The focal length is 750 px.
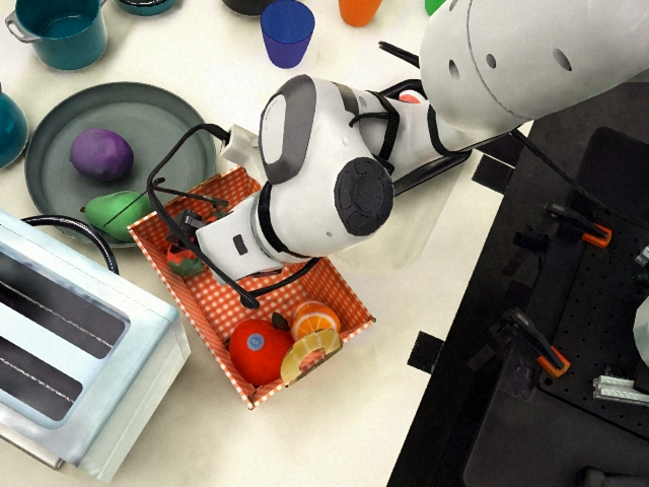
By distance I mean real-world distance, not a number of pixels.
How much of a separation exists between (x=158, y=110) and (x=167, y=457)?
18.91 inches

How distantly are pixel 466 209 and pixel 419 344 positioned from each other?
213 millimetres

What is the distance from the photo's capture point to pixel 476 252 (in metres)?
1.042

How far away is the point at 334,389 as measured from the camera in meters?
0.950

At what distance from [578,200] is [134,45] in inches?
27.58

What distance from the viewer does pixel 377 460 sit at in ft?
3.023

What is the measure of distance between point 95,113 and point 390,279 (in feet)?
1.561

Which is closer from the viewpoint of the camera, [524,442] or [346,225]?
[346,225]

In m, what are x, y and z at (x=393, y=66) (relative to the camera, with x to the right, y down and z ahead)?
(0.106, -0.270, 1.150)

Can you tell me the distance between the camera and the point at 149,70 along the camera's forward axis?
3.635ft

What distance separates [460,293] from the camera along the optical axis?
1016mm

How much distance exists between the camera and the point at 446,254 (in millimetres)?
1037

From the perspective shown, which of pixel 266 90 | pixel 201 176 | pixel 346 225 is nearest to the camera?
pixel 346 225

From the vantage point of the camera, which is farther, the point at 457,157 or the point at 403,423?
the point at 457,157

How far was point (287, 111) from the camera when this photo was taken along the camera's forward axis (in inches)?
28.00

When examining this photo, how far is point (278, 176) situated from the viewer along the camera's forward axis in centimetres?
72.7

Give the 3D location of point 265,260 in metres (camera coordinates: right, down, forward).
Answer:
(-0.061, 0.017, 0.774)
